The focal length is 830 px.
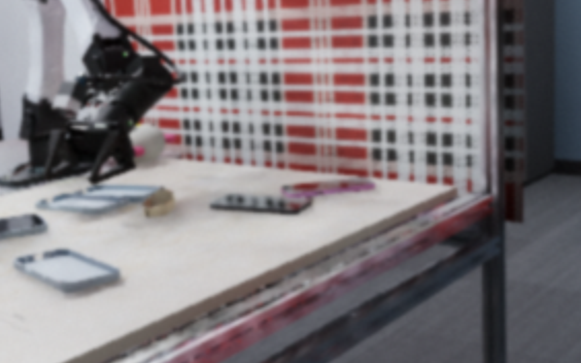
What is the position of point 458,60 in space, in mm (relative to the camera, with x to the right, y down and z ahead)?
(279, -200, 1366)

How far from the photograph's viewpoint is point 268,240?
42.63 inches

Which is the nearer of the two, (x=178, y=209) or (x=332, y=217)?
(x=332, y=217)

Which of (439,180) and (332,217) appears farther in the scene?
(439,180)

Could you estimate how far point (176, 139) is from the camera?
1808 mm

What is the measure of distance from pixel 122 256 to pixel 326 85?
0.628 metres

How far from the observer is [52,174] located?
4.112 ft

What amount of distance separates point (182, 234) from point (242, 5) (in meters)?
0.644

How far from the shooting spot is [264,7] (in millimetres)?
1588

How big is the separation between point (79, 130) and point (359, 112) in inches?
20.00

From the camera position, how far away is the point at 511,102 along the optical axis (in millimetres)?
1324

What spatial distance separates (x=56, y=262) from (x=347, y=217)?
402mm

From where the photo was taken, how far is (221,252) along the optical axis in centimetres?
104.0

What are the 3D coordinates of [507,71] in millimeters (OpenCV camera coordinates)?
(349, -177, 1318)

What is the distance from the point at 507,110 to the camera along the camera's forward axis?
4.366 ft

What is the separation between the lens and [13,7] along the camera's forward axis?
2083 millimetres

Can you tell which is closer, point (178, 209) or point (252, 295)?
point (252, 295)
